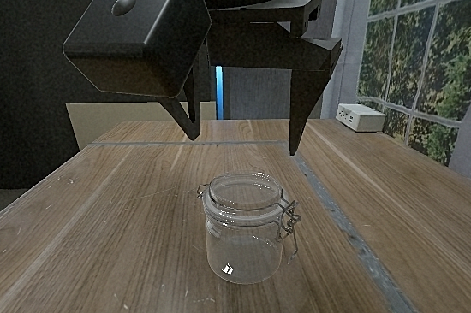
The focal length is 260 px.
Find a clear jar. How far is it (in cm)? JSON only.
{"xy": [234, 203], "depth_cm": 21.4}
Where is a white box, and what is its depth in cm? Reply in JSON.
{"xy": [372, 122], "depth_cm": 67.2}
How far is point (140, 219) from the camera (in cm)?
34.8
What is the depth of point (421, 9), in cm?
52.8
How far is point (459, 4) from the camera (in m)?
0.45
